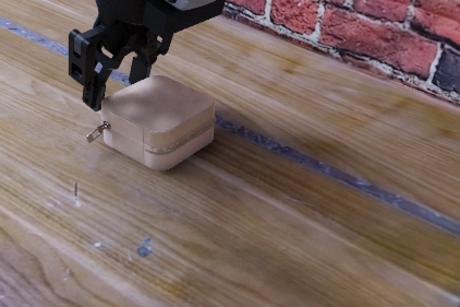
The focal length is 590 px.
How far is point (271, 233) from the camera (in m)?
0.573
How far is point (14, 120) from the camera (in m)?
0.677
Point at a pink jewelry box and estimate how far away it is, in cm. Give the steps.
Location: (174, 109)
Opposite edges: (103, 99), (209, 143)
Apparent size = sqrt((209 - 103)^2 + (143 - 99)^2) = 115 px
Actual size ≈ 12.5 cm
Depth = focal length * actual size / apparent size = 590 * 12.5 / 115 = 64.1 cm
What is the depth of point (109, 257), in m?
0.523
